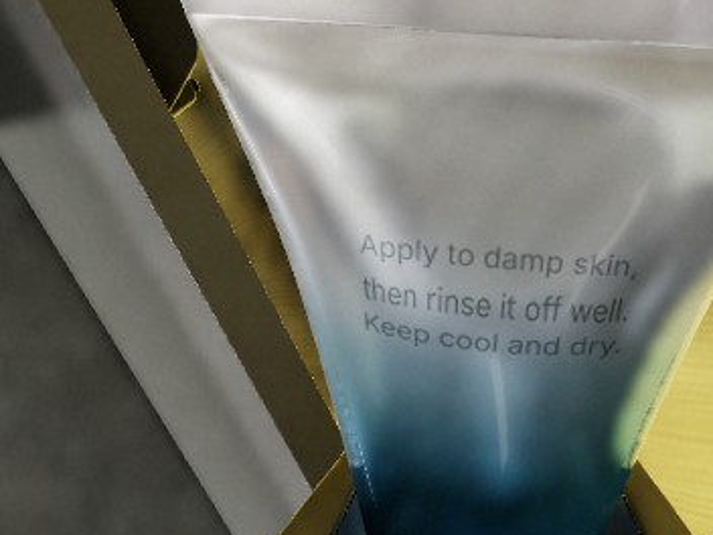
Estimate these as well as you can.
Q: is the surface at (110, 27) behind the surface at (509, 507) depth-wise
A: Yes
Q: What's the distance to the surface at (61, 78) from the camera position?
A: 17.4 centimeters
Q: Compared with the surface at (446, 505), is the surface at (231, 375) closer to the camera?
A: No
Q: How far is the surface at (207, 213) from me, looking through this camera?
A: 16.9 centimeters
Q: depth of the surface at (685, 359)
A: 18.7 centimeters
